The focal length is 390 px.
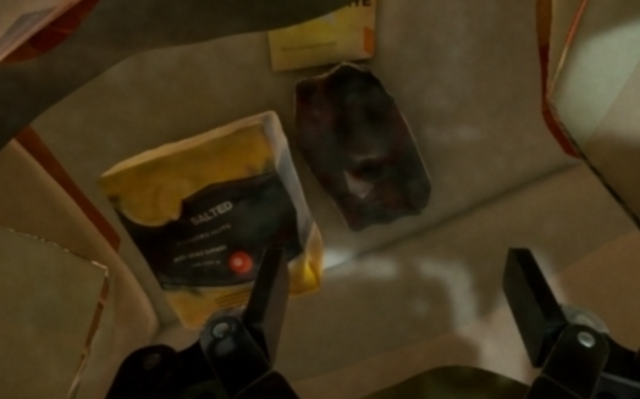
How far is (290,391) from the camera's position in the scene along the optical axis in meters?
0.099

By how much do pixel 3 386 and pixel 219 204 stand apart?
0.149 metres

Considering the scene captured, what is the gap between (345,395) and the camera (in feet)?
0.987

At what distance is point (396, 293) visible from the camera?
38.3 centimetres

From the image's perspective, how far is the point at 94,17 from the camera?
9.2cm

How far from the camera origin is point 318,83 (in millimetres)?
322

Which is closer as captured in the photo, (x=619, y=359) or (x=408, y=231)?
(x=619, y=359)

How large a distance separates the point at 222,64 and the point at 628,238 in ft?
1.187

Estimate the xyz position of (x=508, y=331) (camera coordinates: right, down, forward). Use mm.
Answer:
(139, 96, 282)

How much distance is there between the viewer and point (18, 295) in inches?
9.88

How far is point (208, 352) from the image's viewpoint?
114 millimetres

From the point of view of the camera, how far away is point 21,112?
13.3 centimetres

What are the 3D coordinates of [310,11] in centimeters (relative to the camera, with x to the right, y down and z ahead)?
(-0.2, -4.6, 9.4)

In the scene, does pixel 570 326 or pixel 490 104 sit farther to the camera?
pixel 490 104

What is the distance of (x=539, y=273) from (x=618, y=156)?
0.280 ft

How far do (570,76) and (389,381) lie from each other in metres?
0.247

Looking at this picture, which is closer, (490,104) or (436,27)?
(436,27)
